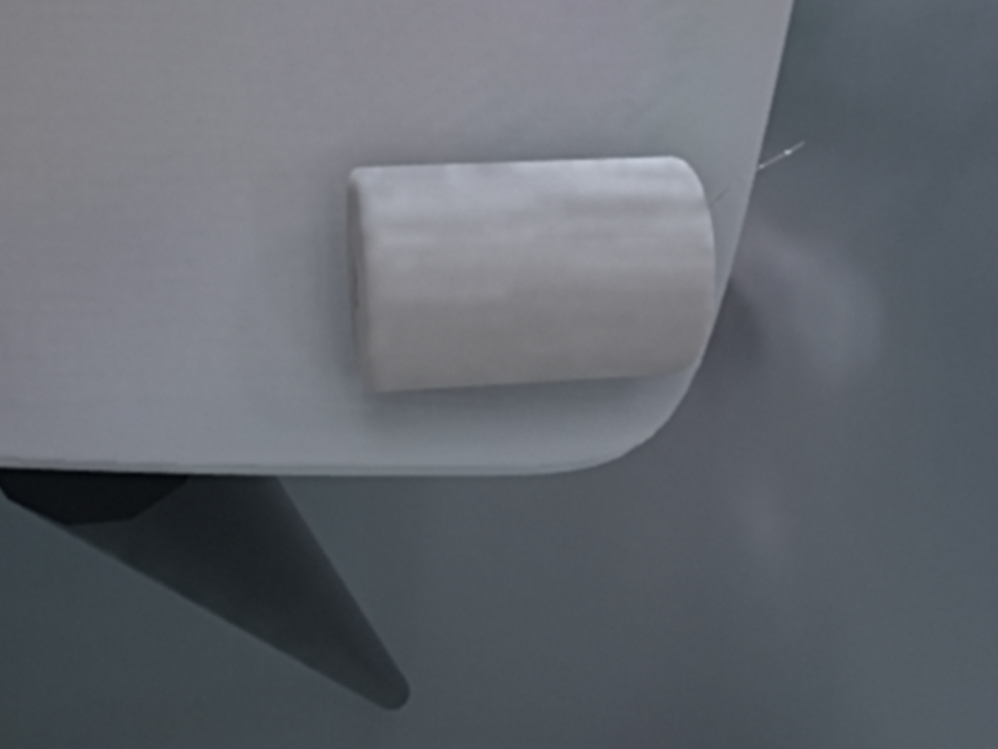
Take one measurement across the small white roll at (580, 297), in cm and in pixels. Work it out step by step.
Real size: about 3.9 cm
Endpoints: (572, 160), (585, 378)
Size in the image = sqrt((585 - 572)^2 + (378 - 160)^2) = 218 px
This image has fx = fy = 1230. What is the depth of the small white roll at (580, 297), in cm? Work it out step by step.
Depth = focal length * real size / size in the image = 1230 * 3.9 / 218 = 22.0 cm
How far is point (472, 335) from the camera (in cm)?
21.1
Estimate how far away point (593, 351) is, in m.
0.22
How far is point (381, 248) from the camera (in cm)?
20.5
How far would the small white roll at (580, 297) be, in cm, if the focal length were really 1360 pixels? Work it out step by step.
Depth = focal length * real size / size in the image = 1360 * 3.9 / 218 = 24.3 cm
